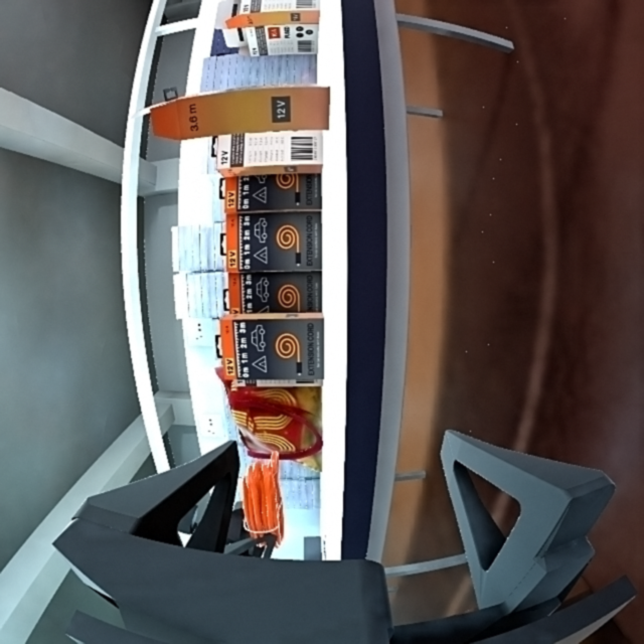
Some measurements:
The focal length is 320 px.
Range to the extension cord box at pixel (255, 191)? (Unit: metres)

0.522 metres.

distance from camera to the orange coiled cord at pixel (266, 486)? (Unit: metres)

0.337 metres.

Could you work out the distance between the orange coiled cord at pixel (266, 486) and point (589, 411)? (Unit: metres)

0.885 metres.

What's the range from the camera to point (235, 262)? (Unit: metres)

0.551 metres.

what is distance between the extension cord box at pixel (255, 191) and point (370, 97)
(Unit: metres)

0.383 metres.

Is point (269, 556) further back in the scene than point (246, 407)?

No.

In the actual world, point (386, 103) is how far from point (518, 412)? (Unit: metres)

1.174 metres.

